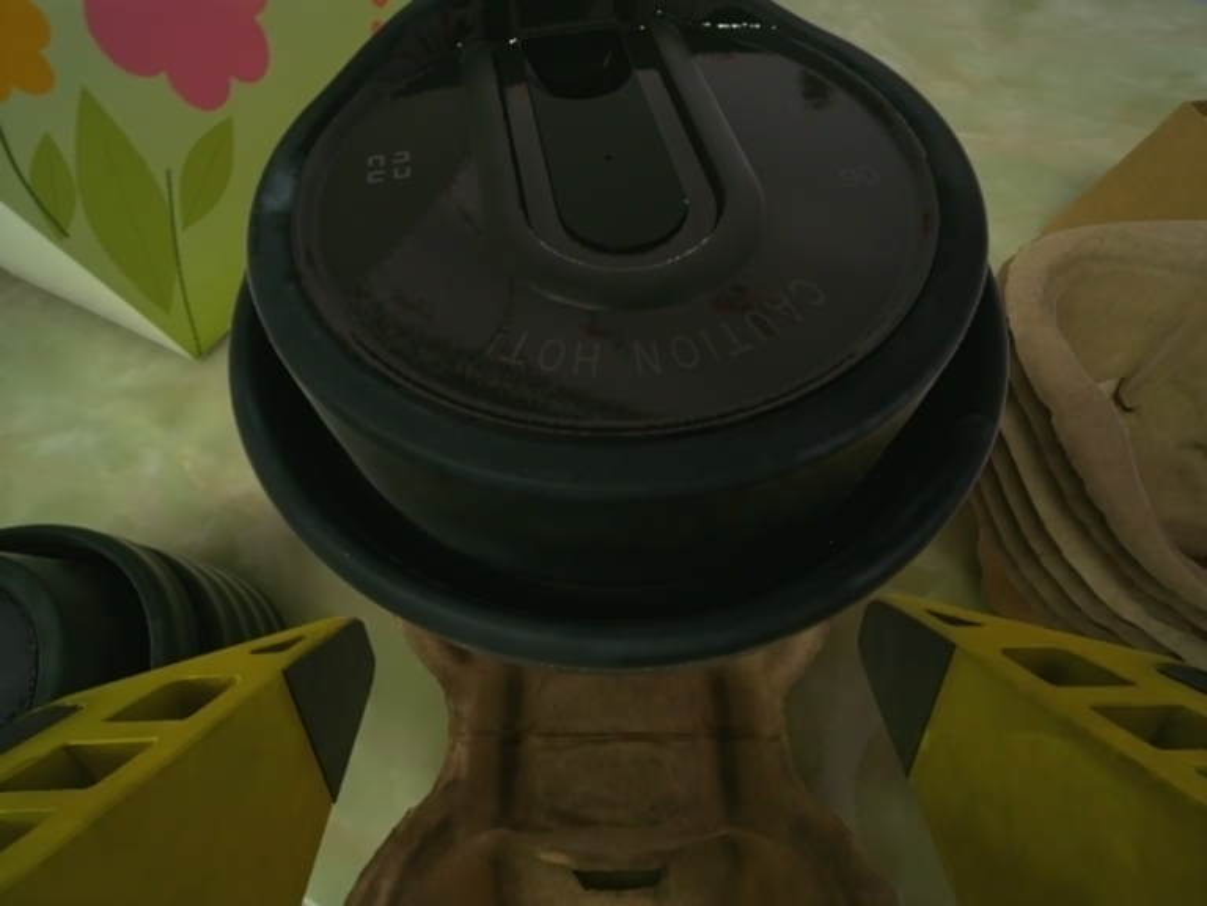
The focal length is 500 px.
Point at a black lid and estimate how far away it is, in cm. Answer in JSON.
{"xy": [484, 353], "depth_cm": 4.0}
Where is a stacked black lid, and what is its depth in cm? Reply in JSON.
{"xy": [231, 593], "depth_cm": 14.0}
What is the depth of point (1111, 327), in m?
0.131
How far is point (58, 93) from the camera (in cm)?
13.5
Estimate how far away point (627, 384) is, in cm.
3.9
